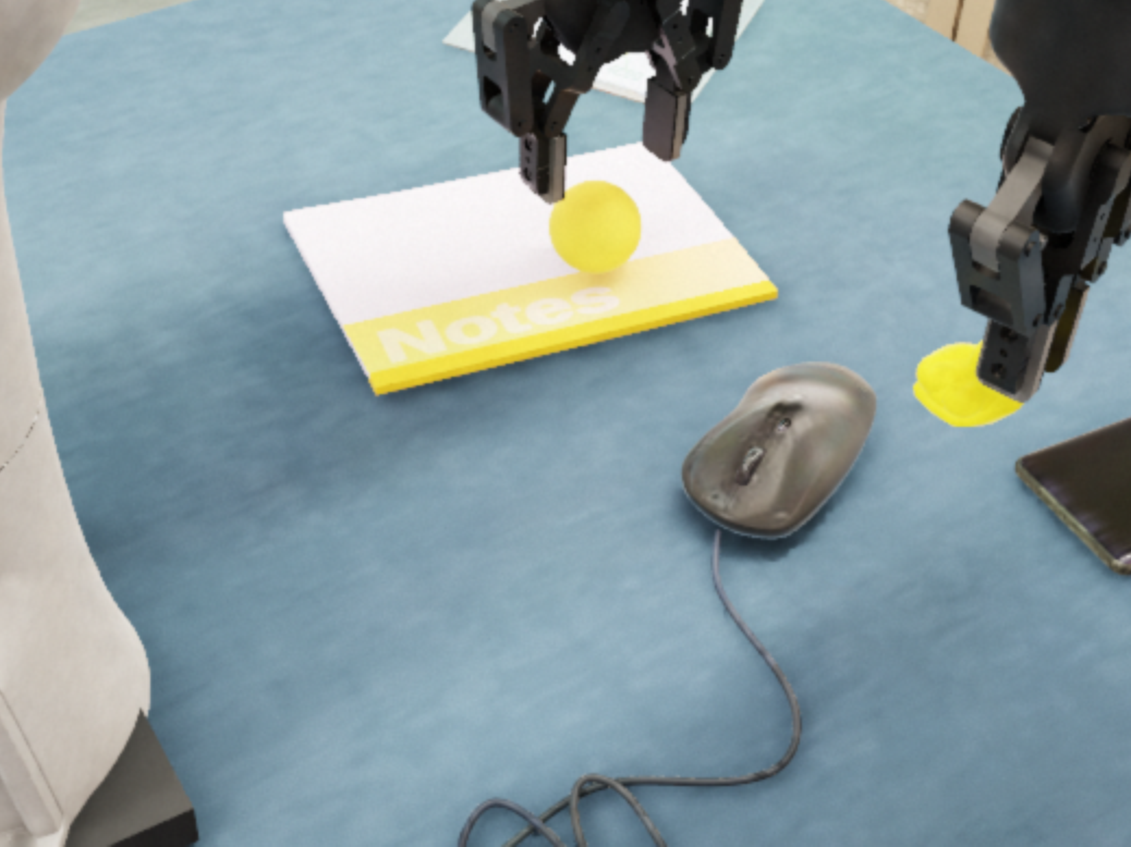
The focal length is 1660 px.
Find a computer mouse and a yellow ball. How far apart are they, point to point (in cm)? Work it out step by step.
Computer mouse: at (789, 462), depth ≈ 68.3 cm
Yellow ball: at (580, 229), depth ≈ 78.8 cm
Gap across the image ≈ 13.7 cm
Depth gap = 78.8 − 68.3 = 10.5 cm
Total distance = √(gap across the image² + depth gap²) = √(13.7² + 10.5²) = 17.3 cm
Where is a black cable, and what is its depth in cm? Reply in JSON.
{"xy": [761, 649], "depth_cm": 64.1}
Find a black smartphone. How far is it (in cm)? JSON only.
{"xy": [1125, 477], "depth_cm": 72.0}
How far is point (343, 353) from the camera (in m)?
0.769
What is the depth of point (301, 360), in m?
0.764
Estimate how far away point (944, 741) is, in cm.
61.6
